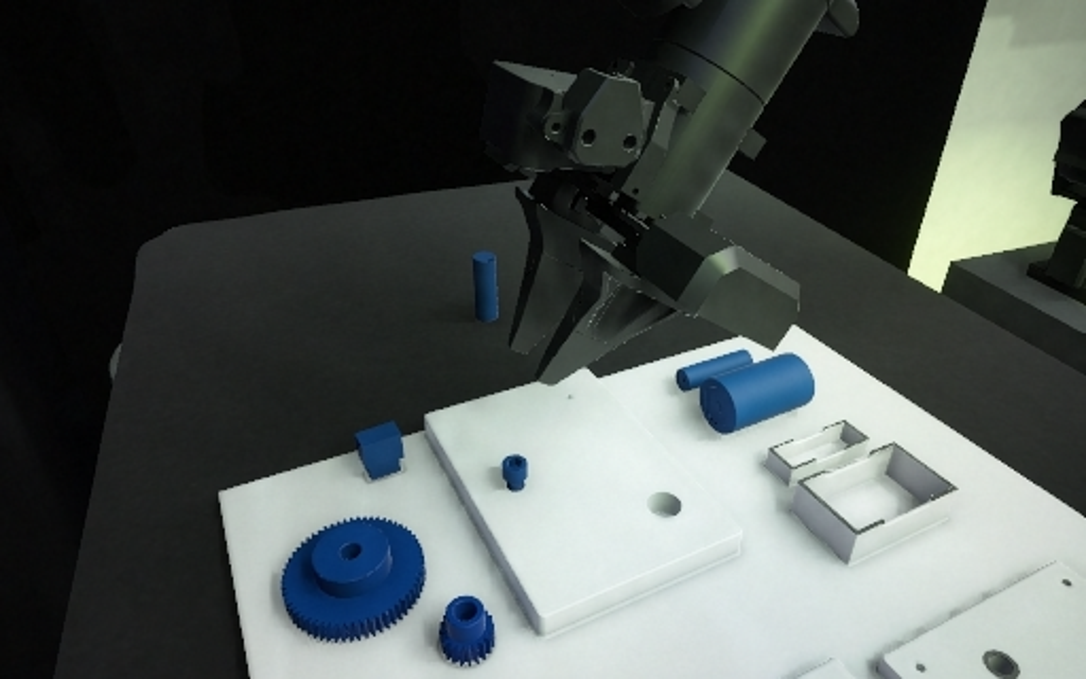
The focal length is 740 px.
- the blue cylinder at (482, 306) range from camera: 0.531 meters.
- distance the blue cylinder at (482, 306) to the thick blue cylinder at (747, 406): 0.210 meters.
- the thick blue cylinder at (747, 406) real width: 0.032 meters.
- the thick blue cylinder at (747, 406) max extent: 0.065 meters.
- distance from camera to the thick blue cylinder at (747, 406): 0.404 meters.
